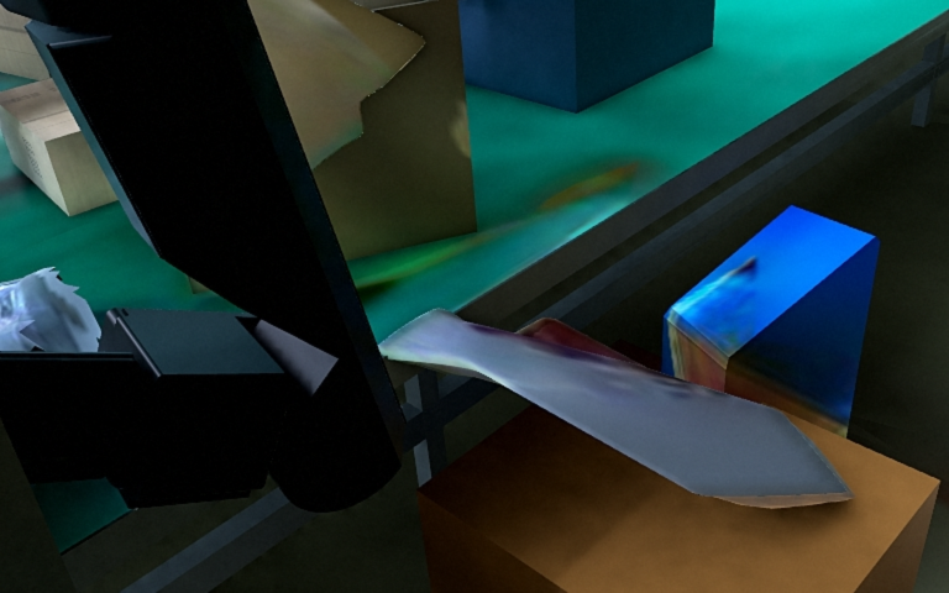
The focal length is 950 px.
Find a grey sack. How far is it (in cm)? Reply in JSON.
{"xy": [639, 404], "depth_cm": 91.4}
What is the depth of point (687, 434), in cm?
91.6
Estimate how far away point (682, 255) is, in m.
2.063
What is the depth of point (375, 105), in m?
0.916
